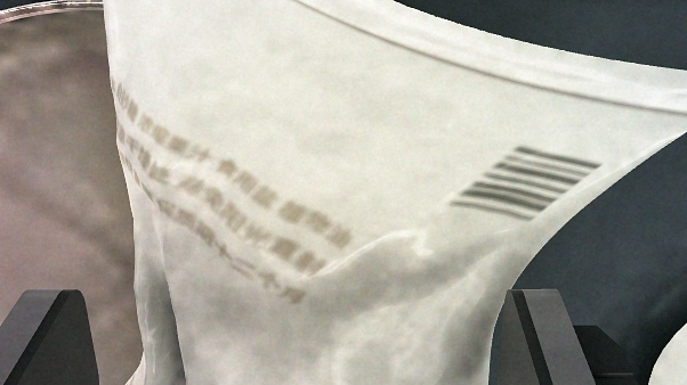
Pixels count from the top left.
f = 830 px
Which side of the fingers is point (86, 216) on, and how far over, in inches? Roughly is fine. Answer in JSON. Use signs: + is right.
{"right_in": -2}

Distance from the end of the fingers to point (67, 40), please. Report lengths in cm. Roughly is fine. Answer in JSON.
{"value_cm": 8}

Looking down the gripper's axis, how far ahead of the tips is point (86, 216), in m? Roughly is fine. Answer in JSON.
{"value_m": 0.07}

